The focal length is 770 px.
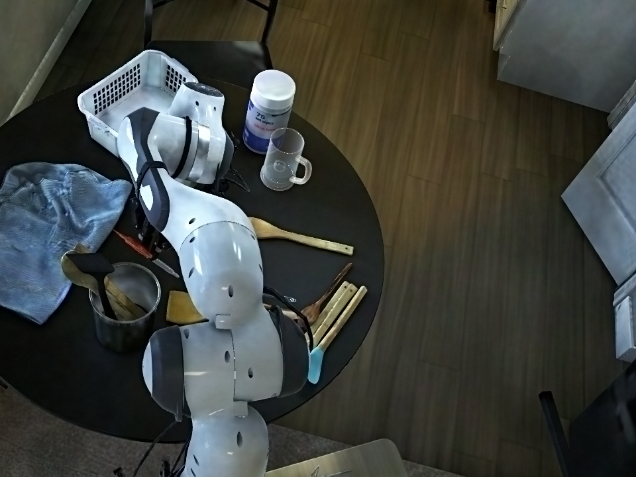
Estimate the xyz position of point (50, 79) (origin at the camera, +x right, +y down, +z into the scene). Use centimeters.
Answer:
(-106.4, -63.3, 301.8)

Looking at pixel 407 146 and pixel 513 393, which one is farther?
pixel 407 146

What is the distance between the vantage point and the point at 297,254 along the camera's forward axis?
1905 mm

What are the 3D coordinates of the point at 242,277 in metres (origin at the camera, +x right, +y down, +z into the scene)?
(-0.095, 0.049, 0.964)

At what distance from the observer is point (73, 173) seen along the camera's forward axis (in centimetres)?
184.2

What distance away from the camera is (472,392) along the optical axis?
8.723 feet

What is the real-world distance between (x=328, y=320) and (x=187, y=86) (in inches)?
29.20

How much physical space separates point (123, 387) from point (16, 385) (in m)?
0.217

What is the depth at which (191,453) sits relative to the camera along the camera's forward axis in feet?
3.273

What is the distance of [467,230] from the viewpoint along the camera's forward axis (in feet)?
9.995

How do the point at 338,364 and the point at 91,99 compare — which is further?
the point at 91,99

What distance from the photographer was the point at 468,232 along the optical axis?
304.2 centimetres

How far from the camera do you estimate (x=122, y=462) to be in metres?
2.276

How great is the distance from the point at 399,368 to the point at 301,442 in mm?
447

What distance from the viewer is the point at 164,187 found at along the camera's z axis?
1072mm

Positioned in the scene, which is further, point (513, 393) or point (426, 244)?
point (426, 244)

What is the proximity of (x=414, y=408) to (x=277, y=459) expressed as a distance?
50.2 centimetres
